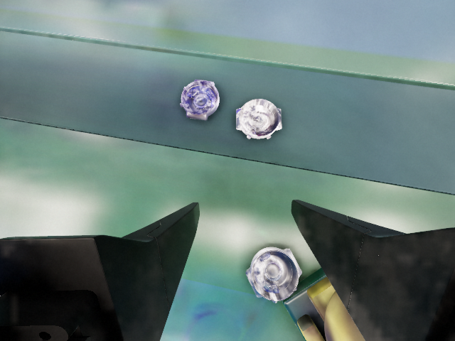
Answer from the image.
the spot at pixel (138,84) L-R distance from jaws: 13 centimetres to the left
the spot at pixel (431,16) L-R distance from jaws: 24 centimetres to the right
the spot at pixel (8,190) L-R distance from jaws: 27 centimetres to the left
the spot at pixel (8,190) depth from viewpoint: 17 centimetres
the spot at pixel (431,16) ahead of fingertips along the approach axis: 13 centimetres
